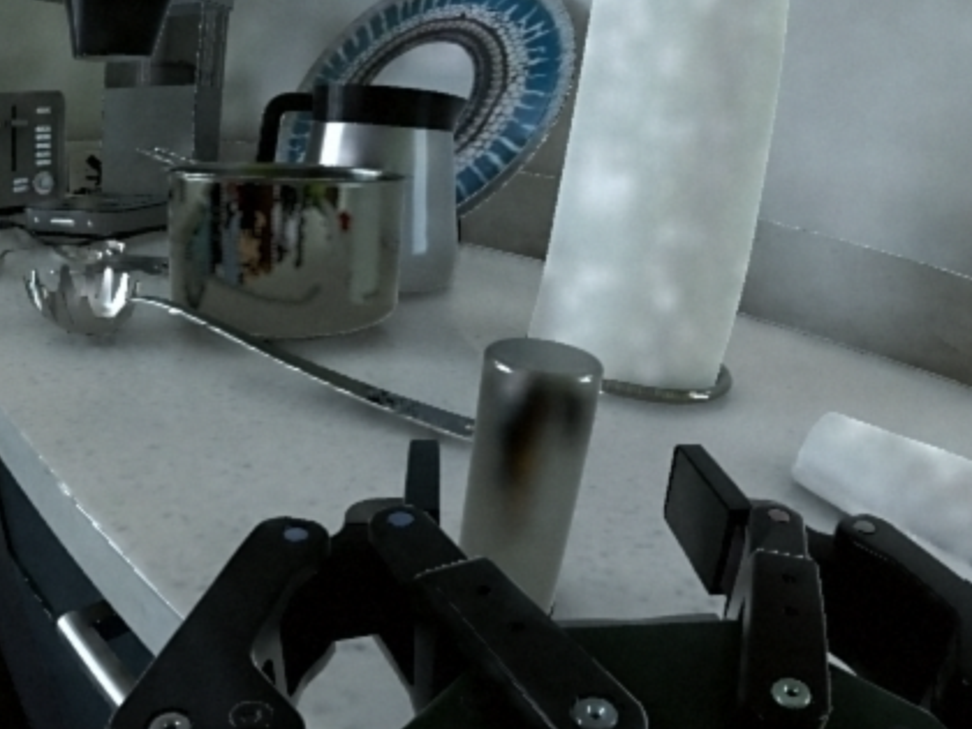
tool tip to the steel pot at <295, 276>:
25.4 cm
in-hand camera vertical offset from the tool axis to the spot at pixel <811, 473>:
down by 5.4 cm
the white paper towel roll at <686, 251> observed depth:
34.7 cm
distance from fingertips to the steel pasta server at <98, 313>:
36.1 cm
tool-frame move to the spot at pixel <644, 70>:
right by 8.4 cm; up by 13.4 cm; forward by 21.1 cm
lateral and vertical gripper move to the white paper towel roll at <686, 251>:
right by 10.9 cm; up by 3.5 cm
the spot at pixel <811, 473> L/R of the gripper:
right
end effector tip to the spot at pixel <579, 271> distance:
23.4 cm
